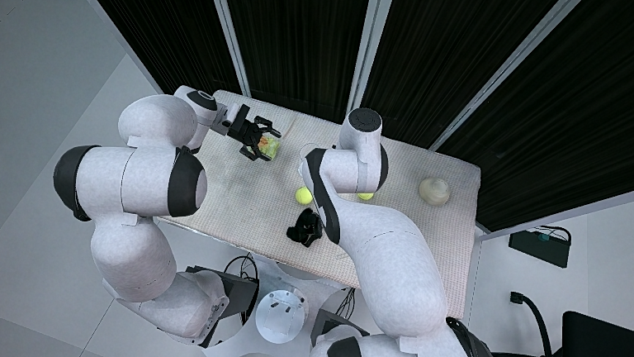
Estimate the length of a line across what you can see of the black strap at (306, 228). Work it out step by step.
Actual size ~ 10.1 cm
Edges: (297, 220), (317, 238)
Size in the image = sqrt((317 - 297)**2 + (238 - 220)**2) = 27 px
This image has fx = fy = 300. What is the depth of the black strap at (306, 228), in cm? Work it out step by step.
Depth = focal length * actual size / size in the image = 300 * 10.1 / 27 = 112.2 cm
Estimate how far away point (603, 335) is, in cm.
125.2
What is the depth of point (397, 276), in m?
0.355
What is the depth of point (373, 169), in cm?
61.3
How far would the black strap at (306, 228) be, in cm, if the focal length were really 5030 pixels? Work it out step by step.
Depth = focal length * actual size / size in the image = 5030 * 10.1 / 27 = 1881.6 cm
